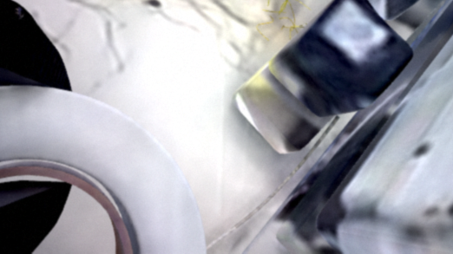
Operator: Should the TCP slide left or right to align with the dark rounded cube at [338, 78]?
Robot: right
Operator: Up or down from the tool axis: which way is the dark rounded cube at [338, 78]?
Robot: up
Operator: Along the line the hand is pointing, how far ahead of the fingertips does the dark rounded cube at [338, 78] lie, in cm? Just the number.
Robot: 7.9
